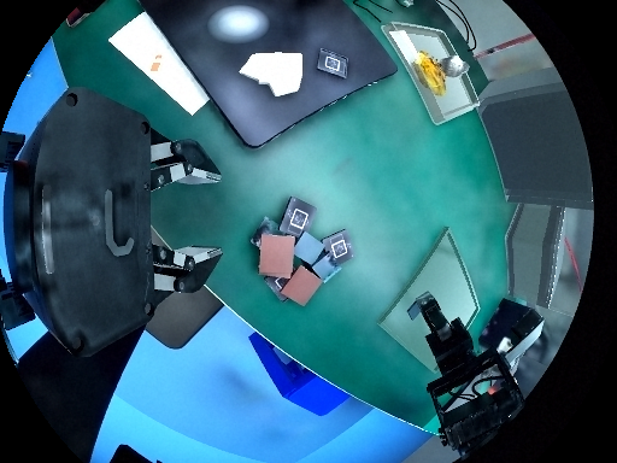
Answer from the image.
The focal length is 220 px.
How far across, left or right, is the white paper sheet at x=192, y=98 from the jaws? Give it in inches. -> Maybe 2.1 inches to the left.
how far left right up down to get on the point at x=392, y=209
Give it in inches. -> Shift 7.1 inches to the right and 0.3 inches up.
Tell me whether the point at x=388, y=252 is left or right of the end effector. -> Should be right.
how far forward must the claw go to be level with the black rectangular plate at x=239, y=34
Give it in inches. -> 1.6 inches from the fingertips.
Is the white paper sheet at x=192, y=98 still farther away than 0.68 inches along the line the tool tip is pointing? -> yep
How far are the pincers' tips from the point at x=235, y=244? Give it in inches. -> It's 3.1 inches.
What is the projected distance from the fingertips to the point at x=388, y=252 along the approach direction? Give it in inches. -> Approximately 6.4 inches.
